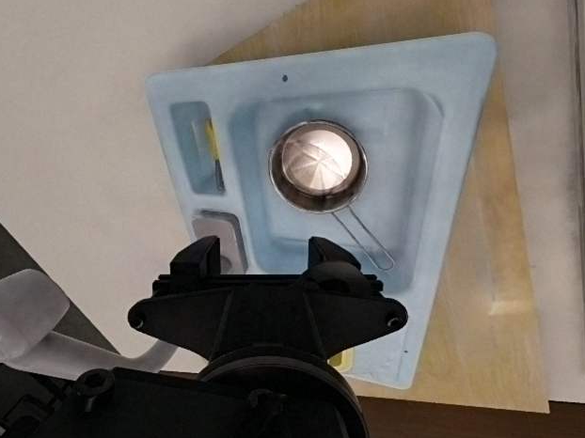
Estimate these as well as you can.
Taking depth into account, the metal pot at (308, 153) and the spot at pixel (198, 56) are 17.4cm apart.
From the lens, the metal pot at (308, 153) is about 29.4cm away.
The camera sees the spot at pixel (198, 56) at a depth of 29.7cm.
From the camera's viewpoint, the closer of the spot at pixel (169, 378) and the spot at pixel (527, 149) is the spot at pixel (169, 378).
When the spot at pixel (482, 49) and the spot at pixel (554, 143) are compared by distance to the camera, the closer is the spot at pixel (482, 49).
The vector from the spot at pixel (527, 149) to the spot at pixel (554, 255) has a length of 13.6cm.
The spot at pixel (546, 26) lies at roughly 23.6cm from the camera.
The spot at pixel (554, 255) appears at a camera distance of 33.8cm.
